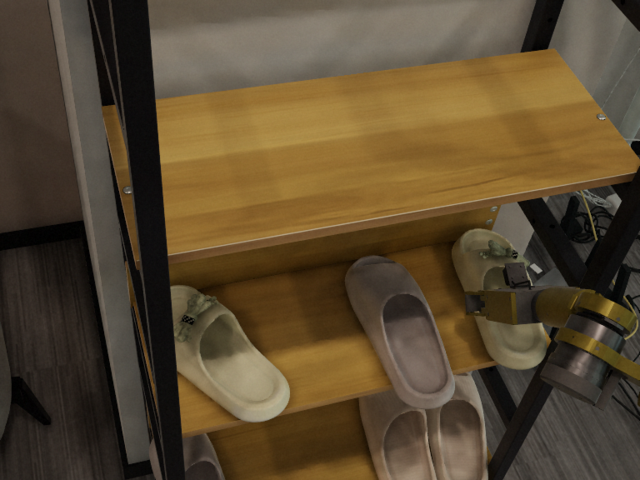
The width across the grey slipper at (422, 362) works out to 0.10 m.
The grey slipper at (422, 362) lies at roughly 1.21 m from the camera.
